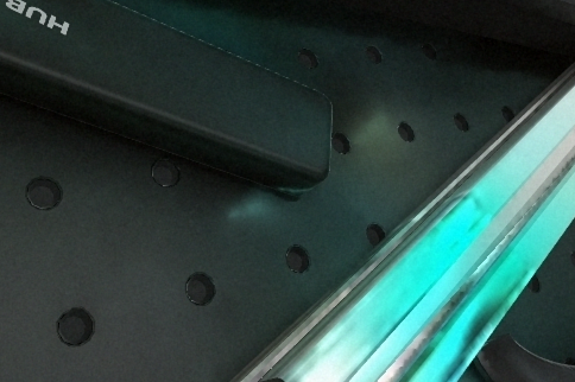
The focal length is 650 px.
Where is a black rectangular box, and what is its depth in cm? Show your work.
Position in the image: (127, 87)
Edge pixels: (115, 133), (162, 23)
Span in pixels = sqrt((162 - 115)^2 + (133 - 23)^2) = 120 px
Physical span: about 2.5 cm
Distance from the camera = focal length * physical span / span in pixels = 650 * 2.5 / 120 = 13.5 cm
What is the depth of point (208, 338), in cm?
12.7
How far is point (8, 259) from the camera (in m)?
0.114
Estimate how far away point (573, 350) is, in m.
0.183
